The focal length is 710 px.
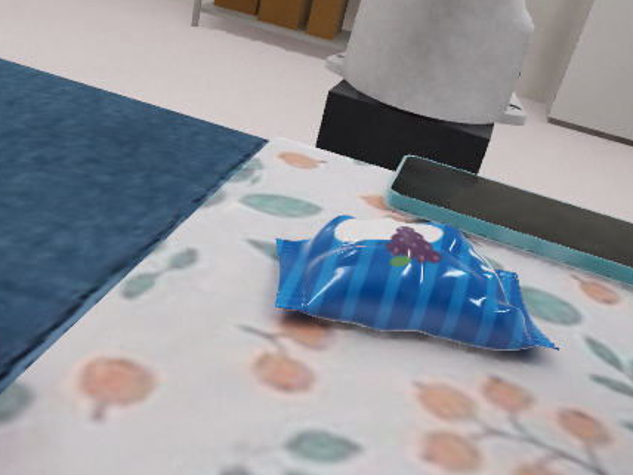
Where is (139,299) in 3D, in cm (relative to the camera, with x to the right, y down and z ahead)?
(-7.0, 2.5, 27.6)

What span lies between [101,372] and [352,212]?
0.635ft

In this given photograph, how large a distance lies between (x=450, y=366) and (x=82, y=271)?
155 millimetres

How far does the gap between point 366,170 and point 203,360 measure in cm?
23.0

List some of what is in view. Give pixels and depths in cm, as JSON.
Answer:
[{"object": "blue small snack packet", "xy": [428, 273], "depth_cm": 29.1}]

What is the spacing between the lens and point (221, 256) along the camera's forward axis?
32.0cm

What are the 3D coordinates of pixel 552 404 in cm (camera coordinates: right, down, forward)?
(9.1, 6.5, 27.7)

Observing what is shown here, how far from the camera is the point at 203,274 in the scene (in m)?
0.30

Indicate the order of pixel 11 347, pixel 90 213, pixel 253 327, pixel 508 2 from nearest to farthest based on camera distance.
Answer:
pixel 11 347
pixel 253 327
pixel 90 213
pixel 508 2

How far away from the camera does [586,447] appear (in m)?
0.26

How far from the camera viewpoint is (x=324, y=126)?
0.62 meters

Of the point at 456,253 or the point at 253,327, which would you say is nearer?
the point at 253,327

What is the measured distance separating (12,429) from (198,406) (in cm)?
5.8

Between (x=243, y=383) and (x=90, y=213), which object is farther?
(x=90, y=213)

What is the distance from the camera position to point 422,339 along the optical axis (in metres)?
0.30

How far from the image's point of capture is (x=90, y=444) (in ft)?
0.68

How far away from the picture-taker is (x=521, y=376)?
290 millimetres

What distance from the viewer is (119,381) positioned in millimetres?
233
